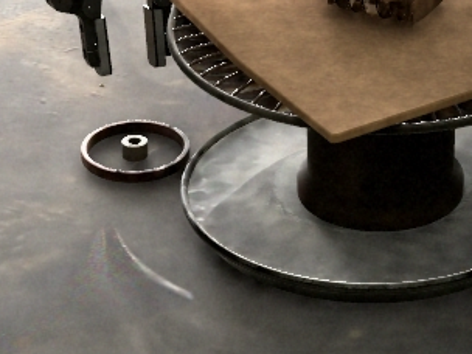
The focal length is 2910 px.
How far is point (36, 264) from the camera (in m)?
1.756
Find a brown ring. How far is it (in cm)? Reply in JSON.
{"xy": [123, 174], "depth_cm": 182.7}
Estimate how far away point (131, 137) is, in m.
1.857
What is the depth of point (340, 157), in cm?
171.1
